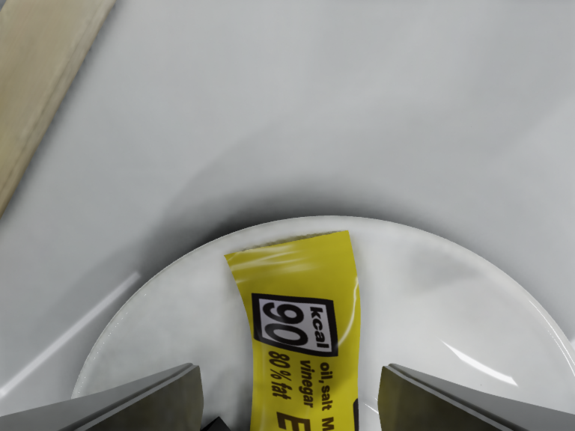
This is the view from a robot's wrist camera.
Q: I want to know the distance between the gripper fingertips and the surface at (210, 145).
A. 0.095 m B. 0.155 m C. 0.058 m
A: C
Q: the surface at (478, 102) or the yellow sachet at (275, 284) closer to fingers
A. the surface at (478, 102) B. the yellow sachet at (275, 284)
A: B
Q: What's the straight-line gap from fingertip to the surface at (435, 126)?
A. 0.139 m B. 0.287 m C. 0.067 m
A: C
